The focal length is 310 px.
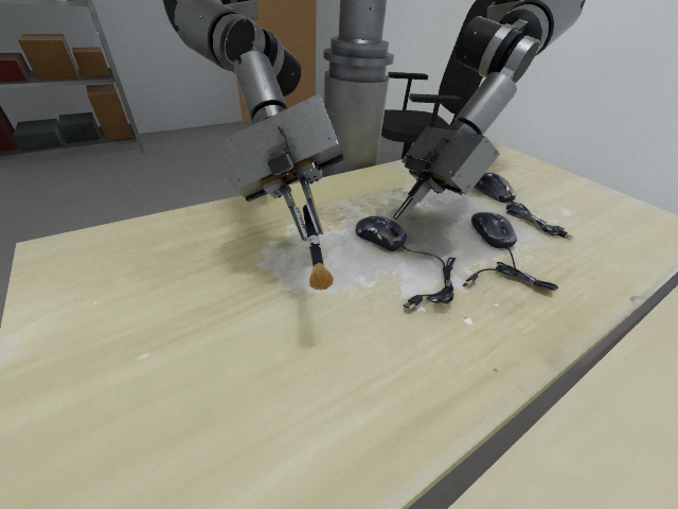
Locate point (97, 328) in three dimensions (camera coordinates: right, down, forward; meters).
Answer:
(-0.311, 0.095, 0.401)

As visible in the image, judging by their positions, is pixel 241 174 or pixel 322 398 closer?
pixel 322 398

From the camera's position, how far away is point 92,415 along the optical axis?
32.1 cm

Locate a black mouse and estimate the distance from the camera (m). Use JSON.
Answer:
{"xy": [392, 241], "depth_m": 0.544}

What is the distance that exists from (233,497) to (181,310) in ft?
0.80

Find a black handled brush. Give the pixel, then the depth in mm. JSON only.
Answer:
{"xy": [316, 280], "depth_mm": 331}

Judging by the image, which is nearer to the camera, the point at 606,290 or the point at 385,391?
the point at 385,391

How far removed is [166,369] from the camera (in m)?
0.36

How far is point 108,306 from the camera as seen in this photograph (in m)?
0.43

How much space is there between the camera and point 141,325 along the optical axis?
40.9 centimetres

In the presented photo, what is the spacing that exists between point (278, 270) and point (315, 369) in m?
0.18

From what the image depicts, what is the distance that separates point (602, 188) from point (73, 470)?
3.668ft

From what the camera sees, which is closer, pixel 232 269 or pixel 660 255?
pixel 232 269

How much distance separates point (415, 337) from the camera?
418 mm

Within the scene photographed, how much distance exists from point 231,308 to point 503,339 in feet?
1.24

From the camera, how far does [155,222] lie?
0.59 meters

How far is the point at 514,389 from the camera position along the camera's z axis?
1.211ft

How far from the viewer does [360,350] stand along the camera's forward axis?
15.69 inches

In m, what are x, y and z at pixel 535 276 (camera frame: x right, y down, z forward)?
(0.334, 0.037, 0.529)
